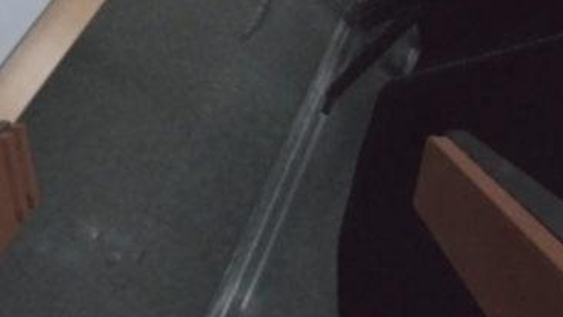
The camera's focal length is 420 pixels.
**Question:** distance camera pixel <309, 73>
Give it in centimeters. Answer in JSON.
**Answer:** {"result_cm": 131.9}

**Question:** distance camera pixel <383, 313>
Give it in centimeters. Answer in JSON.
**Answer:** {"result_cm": 118.8}

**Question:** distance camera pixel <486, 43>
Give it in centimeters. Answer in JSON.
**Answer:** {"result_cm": 133.9}

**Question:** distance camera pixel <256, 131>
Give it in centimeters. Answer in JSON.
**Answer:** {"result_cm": 120.6}

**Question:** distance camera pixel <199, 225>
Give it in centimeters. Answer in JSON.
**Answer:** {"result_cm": 110.4}

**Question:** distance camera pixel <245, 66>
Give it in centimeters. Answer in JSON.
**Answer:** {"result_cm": 119.4}

